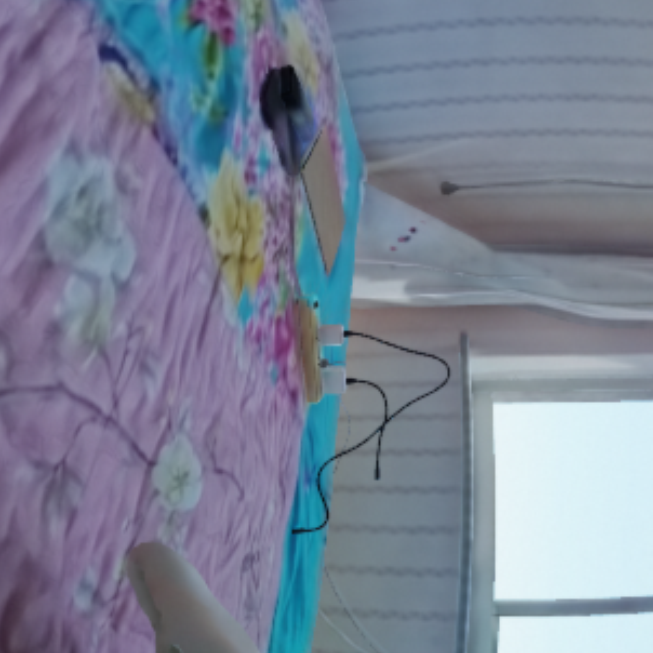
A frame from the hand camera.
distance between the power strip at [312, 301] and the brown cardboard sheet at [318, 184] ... 28.6 cm.
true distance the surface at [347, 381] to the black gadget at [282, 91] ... 50.1 cm.
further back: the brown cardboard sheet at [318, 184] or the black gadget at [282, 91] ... The brown cardboard sheet.
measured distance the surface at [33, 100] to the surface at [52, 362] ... 17.6 cm.
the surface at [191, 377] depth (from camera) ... 53.0 cm.
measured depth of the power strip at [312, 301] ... 93.2 cm.
